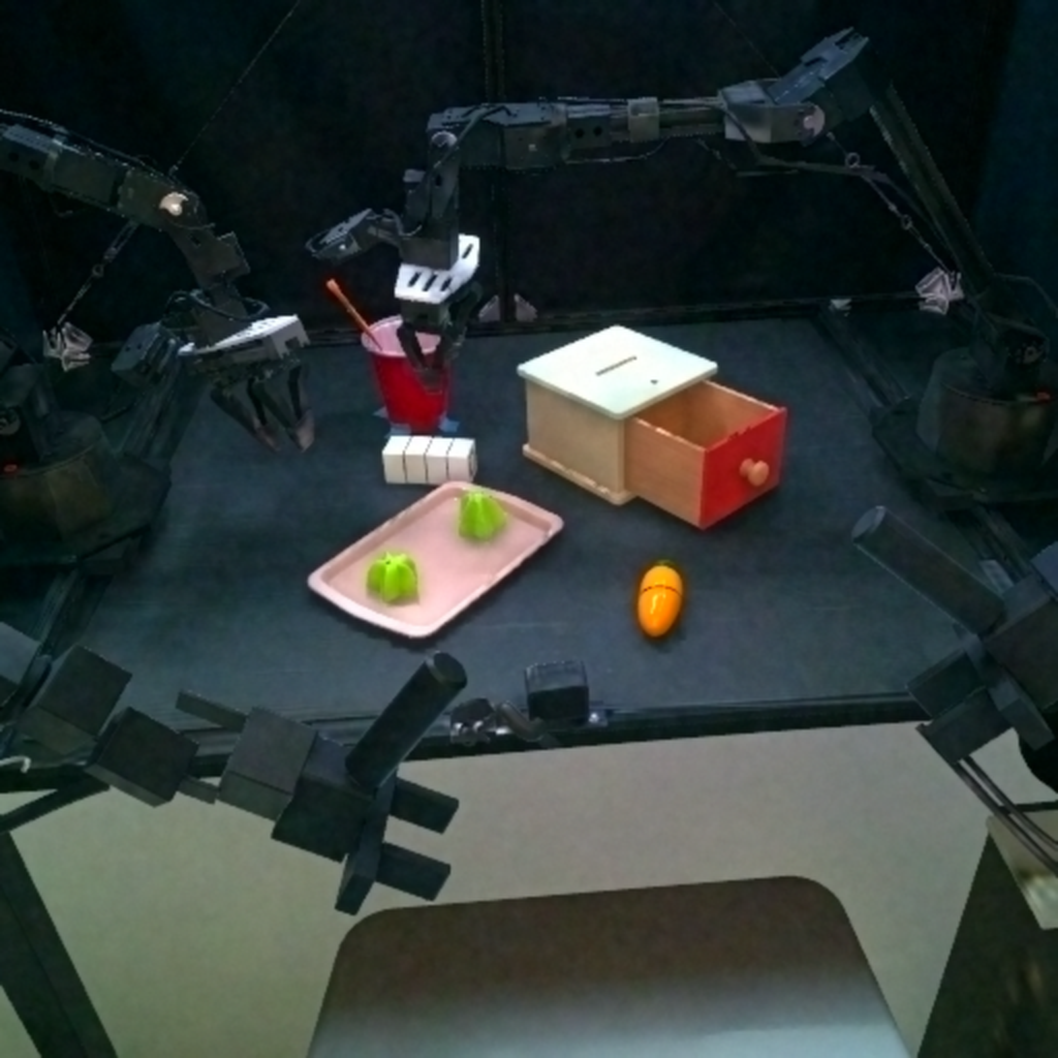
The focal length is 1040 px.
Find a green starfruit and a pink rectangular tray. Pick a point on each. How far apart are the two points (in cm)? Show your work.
Green starfruit: at (478, 515), depth ~ 98.4 cm
Pink rectangular tray: at (465, 579), depth ~ 94.7 cm
Offset in the image plane ~ 6.0 cm
Depth offset = 98.4 - 94.7 = 3.7 cm
Straight-line distance = sqrt(offset in the image plane**2 + depth offset**2) = sqrt(6.0**2 + 3.7**2) = 7.0 cm
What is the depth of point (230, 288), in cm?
91.2
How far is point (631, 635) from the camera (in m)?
0.878
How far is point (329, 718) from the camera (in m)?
0.806
